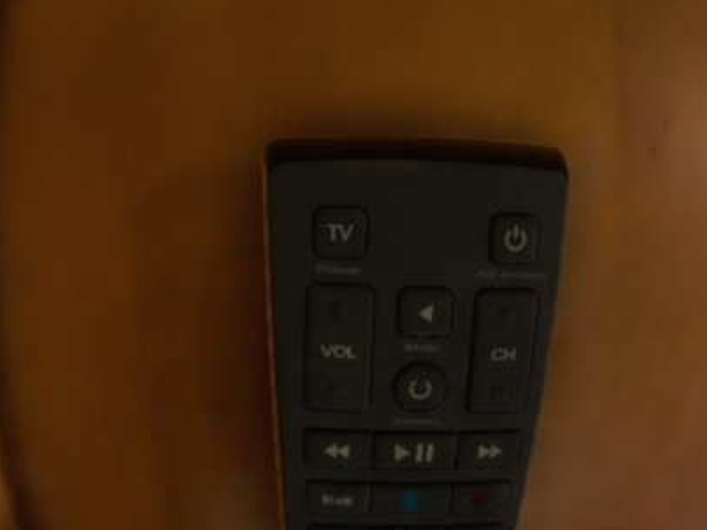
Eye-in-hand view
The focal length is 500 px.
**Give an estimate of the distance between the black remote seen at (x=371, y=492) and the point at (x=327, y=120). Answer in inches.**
I'd say 2.8in.

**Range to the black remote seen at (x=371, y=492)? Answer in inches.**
Maybe 3.2in.

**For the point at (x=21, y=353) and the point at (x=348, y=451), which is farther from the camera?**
Farther: the point at (x=21, y=353)

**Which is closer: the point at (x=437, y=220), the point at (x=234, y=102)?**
The point at (x=437, y=220) is closer.

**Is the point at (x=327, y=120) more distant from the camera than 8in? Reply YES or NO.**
NO.

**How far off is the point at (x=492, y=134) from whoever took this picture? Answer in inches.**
Roughly 3.9in.

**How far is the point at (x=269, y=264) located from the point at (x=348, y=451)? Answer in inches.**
That's roughly 1.3in.

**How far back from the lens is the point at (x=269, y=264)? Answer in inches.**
Around 3.0in.

